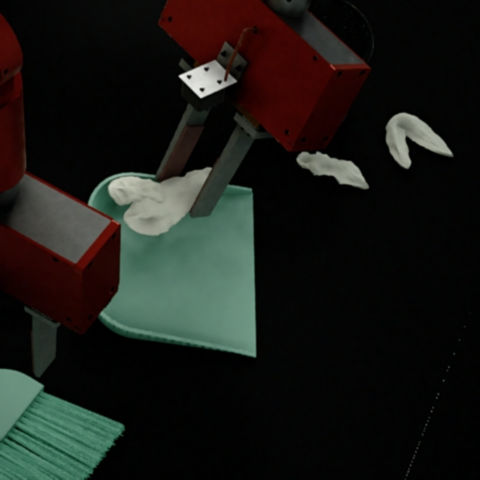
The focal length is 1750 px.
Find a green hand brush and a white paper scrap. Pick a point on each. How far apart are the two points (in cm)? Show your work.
Green hand brush: at (15, 406), depth ≈ 128.1 cm
White paper scrap: at (346, 174), depth ≈ 143.3 cm
Offset across the image ≈ 30.7 cm
Depth offset = 143.3 - 128.1 = 15.2 cm
Total distance = √(offset across the image² + depth offset²) = √(30.7² + 15.2²) = 34.3 cm
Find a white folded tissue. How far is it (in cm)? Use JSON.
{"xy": [400, 130], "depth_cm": 147.0}
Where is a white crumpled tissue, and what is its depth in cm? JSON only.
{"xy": [159, 217], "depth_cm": 134.5}
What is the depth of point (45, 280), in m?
1.08
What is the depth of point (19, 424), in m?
1.28
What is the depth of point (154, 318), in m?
1.35
